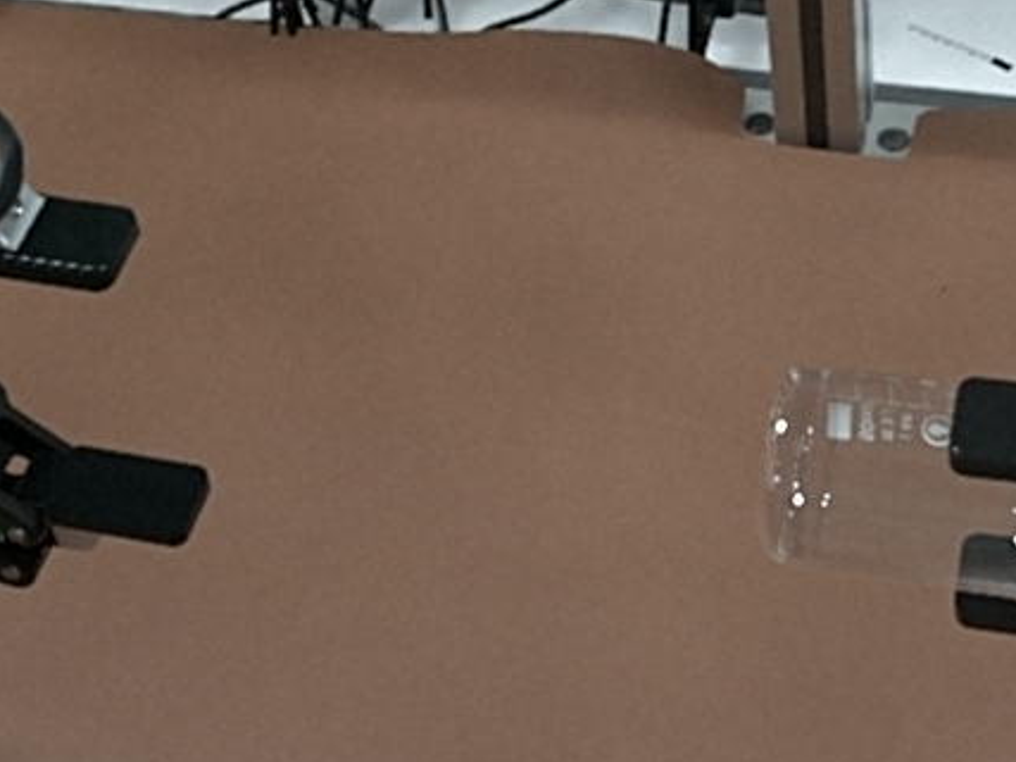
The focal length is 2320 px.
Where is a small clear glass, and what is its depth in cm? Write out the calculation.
Location: (876, 503)
Edge pixels: (893, 580), (931, 379)
Apparent span = √((931 − 893)² + (580 − 379)²) = 205 px
Physical span ≈ 4.3 cm
Depth = focal length × physical span / apparent span = 2320 × 4.3 / 205 = 48.7 cm
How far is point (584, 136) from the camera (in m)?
1.079
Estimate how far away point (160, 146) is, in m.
1.117
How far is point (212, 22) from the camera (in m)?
1.181
